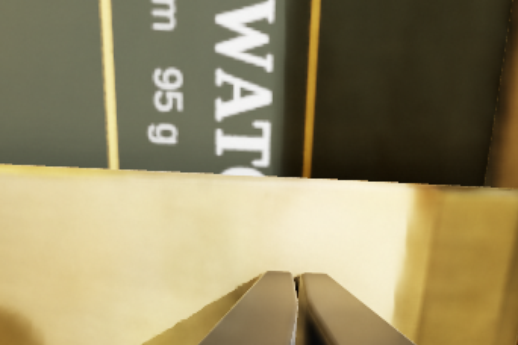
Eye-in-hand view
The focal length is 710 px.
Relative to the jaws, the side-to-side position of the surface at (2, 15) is 5 cm left.
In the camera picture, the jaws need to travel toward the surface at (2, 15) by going up.
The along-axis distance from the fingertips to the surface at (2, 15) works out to 3 cm.
